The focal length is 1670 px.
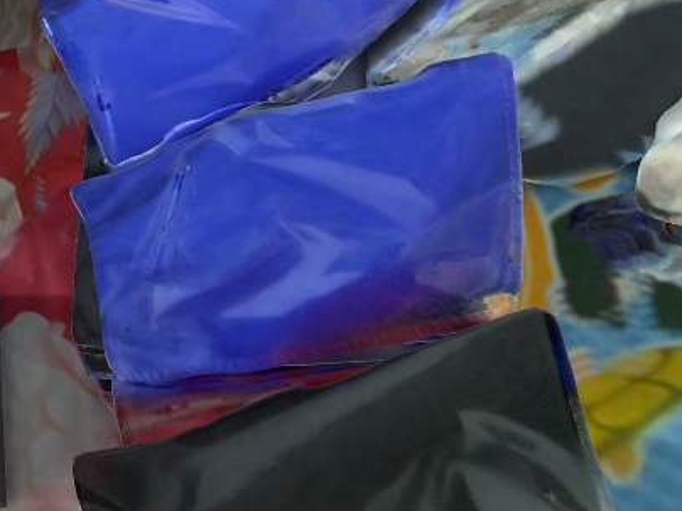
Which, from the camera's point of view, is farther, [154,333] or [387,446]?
[154,333]

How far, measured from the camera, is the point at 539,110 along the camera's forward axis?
1023 mm

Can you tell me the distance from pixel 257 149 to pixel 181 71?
0.283ft

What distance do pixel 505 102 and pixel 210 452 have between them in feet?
0.827

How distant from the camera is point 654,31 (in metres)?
1.039

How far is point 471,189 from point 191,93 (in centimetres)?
17.5

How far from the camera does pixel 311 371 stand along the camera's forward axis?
2.926ft

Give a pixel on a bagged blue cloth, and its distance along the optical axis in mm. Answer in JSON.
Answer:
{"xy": [433, 191], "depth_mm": 905}

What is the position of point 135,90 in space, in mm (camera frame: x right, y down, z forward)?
(-119, -96, 963)

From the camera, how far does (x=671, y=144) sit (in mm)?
1082

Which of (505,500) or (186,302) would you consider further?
(186,302)

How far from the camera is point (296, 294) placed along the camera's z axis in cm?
88.9

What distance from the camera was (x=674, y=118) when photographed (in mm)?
1087

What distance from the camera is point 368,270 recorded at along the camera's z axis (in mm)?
894

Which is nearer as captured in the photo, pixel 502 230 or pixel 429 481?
pixel 429 481

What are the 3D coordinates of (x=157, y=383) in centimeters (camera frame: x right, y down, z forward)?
(-9.8, 6.8, 89.0)

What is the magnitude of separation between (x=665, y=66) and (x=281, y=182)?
0.983 feet

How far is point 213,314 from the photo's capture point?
2.910ft
